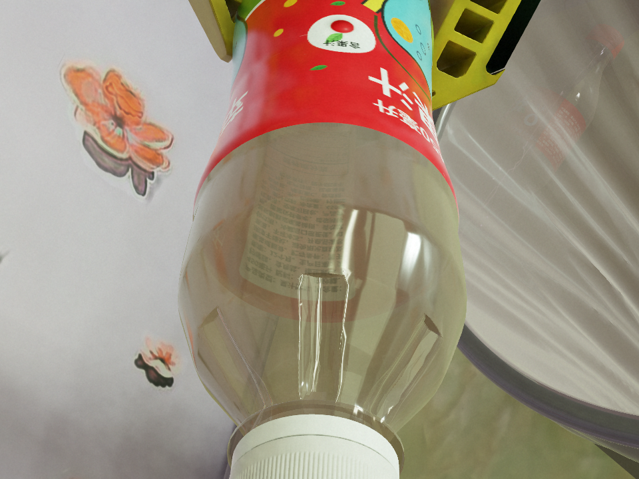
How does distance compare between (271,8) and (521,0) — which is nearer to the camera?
(271,8)

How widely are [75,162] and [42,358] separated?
0.510ft

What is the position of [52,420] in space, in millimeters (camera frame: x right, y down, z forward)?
(-191, 129, 638)

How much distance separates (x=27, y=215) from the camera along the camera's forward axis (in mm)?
653

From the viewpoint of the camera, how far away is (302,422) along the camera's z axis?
149 mm

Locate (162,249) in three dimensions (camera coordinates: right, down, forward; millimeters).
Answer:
(-132, 8, 751)

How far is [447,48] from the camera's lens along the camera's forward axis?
0.29 meters

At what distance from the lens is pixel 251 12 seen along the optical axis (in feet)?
0.82

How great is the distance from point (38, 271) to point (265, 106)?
494 millimetres

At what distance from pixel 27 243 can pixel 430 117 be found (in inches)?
19.27

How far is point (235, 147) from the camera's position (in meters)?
0.19

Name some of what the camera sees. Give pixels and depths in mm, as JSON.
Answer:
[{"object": "plastic bottle", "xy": [339, 221], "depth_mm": 167}]

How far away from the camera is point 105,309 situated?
693 millimetres

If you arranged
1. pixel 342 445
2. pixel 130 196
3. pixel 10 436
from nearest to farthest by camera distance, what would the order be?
1. pixel 342 445
2. pixel 10 436
3. pixel 130 196

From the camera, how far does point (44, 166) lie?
0.67 m

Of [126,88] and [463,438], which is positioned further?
[126,88]

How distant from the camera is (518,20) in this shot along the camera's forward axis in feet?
0.92

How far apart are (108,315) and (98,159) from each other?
0.411 ft
